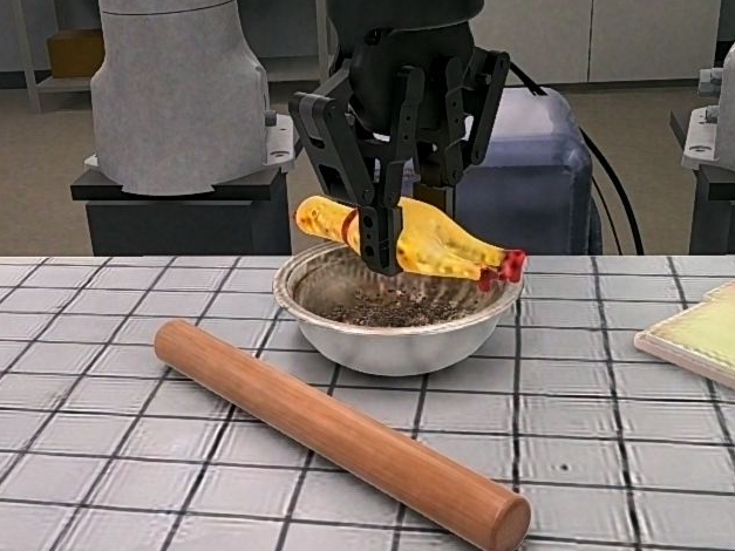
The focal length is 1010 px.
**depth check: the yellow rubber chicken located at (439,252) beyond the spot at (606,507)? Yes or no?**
yes

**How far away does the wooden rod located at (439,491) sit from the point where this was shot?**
around 40.8 centimeters

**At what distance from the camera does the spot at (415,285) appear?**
around 60.3 centimeters

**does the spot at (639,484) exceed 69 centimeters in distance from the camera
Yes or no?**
no

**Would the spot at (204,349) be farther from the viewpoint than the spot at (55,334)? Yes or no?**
no

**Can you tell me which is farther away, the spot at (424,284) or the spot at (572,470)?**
the spot at (424,284)

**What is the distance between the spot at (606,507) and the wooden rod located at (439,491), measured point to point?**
around 7.6 centimeters

